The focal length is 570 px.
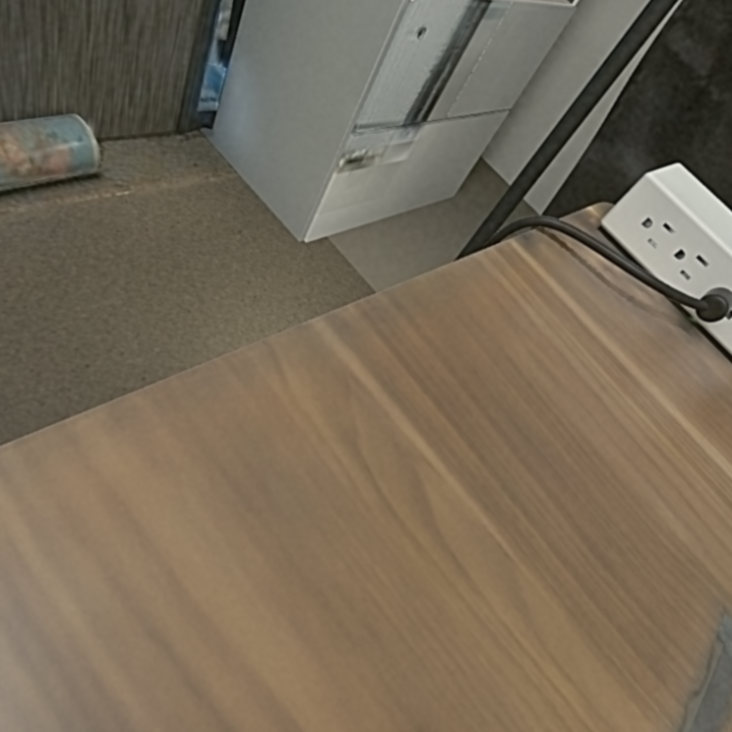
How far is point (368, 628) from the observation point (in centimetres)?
17.2

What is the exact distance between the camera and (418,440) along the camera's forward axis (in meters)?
0.230

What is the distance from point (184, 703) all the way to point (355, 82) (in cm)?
146.3

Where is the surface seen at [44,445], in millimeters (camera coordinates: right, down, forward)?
(-96, 24, 162)

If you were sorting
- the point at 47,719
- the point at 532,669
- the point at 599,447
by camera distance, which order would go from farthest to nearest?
the point at 599,447 → the point at 532,669 → the point at 47,719

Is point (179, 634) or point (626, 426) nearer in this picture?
point (179, 634)

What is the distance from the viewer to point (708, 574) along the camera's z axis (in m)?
0.260

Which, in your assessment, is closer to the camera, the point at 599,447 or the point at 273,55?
the point at 599,447

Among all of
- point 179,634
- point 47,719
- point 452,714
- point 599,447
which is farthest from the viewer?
point 599,447

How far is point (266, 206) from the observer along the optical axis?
1731mm

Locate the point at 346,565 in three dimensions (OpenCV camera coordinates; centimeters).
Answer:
(-0.7, 6.7, 18.2)

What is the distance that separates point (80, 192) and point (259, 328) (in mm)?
557

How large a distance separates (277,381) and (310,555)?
0.227 ft

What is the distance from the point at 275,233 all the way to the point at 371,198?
326mm

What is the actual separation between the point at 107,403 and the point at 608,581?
0.205m

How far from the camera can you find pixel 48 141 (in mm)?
1344

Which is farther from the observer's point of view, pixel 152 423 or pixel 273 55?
pixel 273 55

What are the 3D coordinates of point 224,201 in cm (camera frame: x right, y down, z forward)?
(-40.7, -45.8, 166.1)

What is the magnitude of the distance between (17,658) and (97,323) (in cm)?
121.8

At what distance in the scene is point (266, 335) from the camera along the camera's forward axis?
4.662ft

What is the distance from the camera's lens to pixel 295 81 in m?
1.512

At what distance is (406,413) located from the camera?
23.6 cm

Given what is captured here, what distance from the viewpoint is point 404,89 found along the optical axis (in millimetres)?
1489
